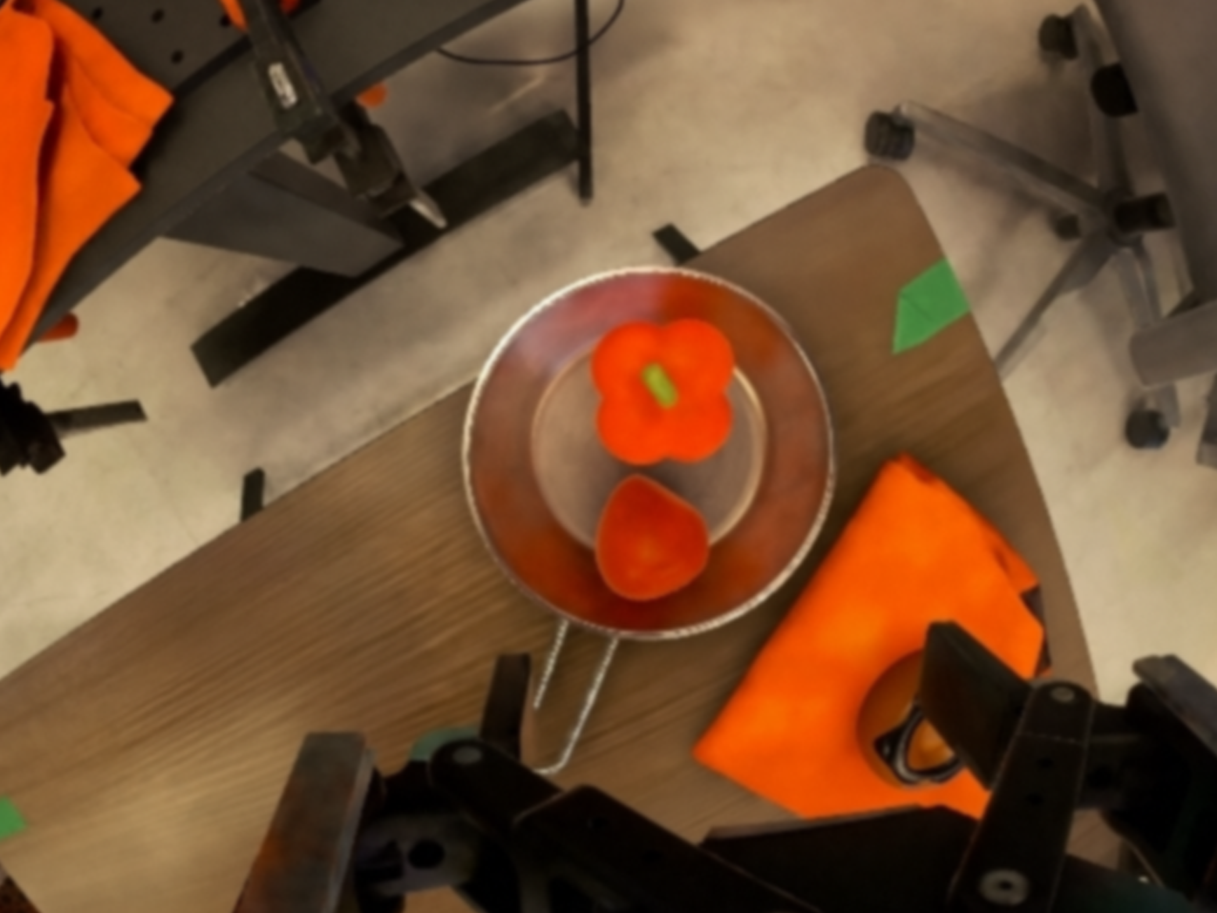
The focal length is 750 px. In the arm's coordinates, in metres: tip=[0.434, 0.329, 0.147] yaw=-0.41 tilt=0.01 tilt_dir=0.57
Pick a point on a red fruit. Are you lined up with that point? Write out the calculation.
Red fruit: at (641, 555)
Where the gripper would land: (675, 548)
Gap right in the picture: about -0.012 m
Gap up in the picture: about -0.002 m
Picture right, in the arm's axes = (cos(yaw), sin(yaw)) = (cos(-0.41), sin(-0.41)) = (0.917, -0.399)
Picture up, in the arm's axes = (-sin(yaw), cos(yaw)) = (0.399, 0.917)
Move = gap right * picture right + gap up * picture up = -0.012 * (0.917, -0.399) + (-0.002) * (0.399, 0.917) = (-0.012, 0.003) m
New position = tip + move = (0.434, 0.329) + (-0.012, 0.003) = (0.422, 0.332) m
Distance to move = sqrt((-0.012)^2 + 0.003^2) = 0.012 m
Lined up (within 0.02 m)? 0.012 < 0.02, so yes
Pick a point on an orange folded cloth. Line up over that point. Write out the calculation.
Orange folded cloth: at (15, 130)
Where the gripper would land: (675, 548)
Gap right in the picture: about -0.266 m
Gap up in the picture: about 0.181 m
Picture right, in the arm's axes = (cos(yaw), sin(yaw)) = (cos(-0.41), sin(-0.41)) = (0.917, -0.399)
Picture up, in the arm's axes = (-sin(yaw), cos(yaw)) = (0.399, 0.917)
Move = gap right * picture right + gap up * picture up = -0.266 * (0.917, -0.399) + 0.181 * (0.399, 0.917) = (-0.172, 0.272) m
New position = tip + move = (0.434, 0.329) + (-0.172, 0.272) = (0.262, 0.601) m
Distance to move = sqrt((-0.172)^2 + 0.272^2) = 0.322 m
Lined up to begin with (within 0.02 m)? 0.322 >= 0.02, so no
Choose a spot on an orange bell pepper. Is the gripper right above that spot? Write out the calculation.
Orange bell pepper: at (657, 418)
Where the gripper would land: (675, 548)
Gap right in the picture: about -0.007 m
Gap up in the picture: about 0.047 m
Picture right, in the arm's axes = (cos(yaw), sin(yaw)) = (cos(-0.41), sin(-0.41)) = (0.917, -0.399)
Picture up, in the arm's axes = (-sin(yaw), cos(yaw)) = (0.399, 0.917)
Move = gap right * picture right + gap up * picture up = -0.007 * (0.917, -0.399) + 0.047 * (0.399, 0.917) = (0.012, 0.046) m
New position = tip + move = (0.434, 0.329) + (0.012, 0.046) = (0.446, 0.375) m
Distance to move = sqrt(0.012^2 + 0.046^2) = 0.048 m
Lined up (within 0.02 m)? 0.048 >= 0.02, so no
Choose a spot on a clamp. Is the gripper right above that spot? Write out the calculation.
Clamp: at (296, 106)
Where the gripper would land: (675, 548)
Gap right in the picture: about -0.121 m
Gap up in the picture: about 0.156 m
Picture right, in the arm's axes = (cos(yaw), sin(yaw)) = (cos(-0.41), sin(-0.41)) = (0.917, -0.399)
Picture up, in the arm's axes = (-sin(yaw), cos(yaw)) = (0.399, 0.917)
Move = gap right * picture right + gap up * picture up = -0.121 * (0.917, -0.399) + 0.156 * (0.399, 0.917) = (-0.049, 0.191) m
New position = tip + move = (0.434, 0.329) + (-0.049, 0.191) = (0.385, 0.520) m
Distance to move = sqrt((-0.049)^2 + 0.191^2) = 0.197 m
Lined up (within 0.02 m)? 0.197 >= 0.02, so no
